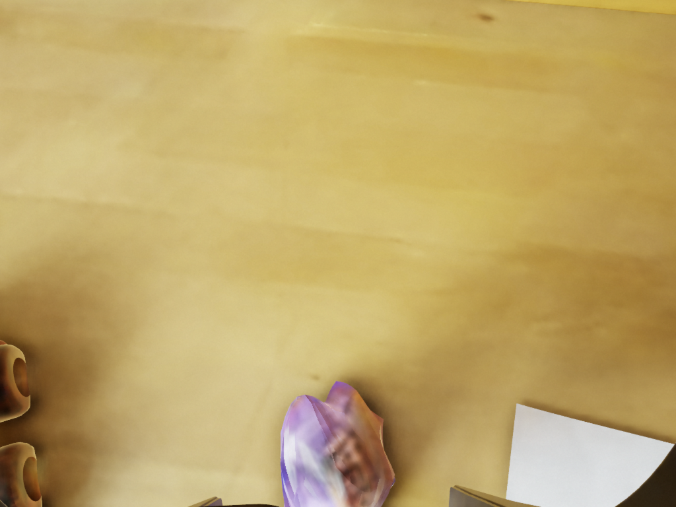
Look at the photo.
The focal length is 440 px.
- viewer distance to the spot at (183, 406): 19.2 cm
- deeper object, the spot at (363, 249) vs the spot at (514, 453): the spot at (363, 249)
- closer to viewer the spot at (71, 166) vs the spot at (585, 502): the spot at (585, 502)
- range to the spot at (315, 308): 20.6 cm
- the spot at (609, 471) camera depth: 18.2 cm
- the spot at (363, 249)–the spot at (609, 471) distance: 13.9 cm
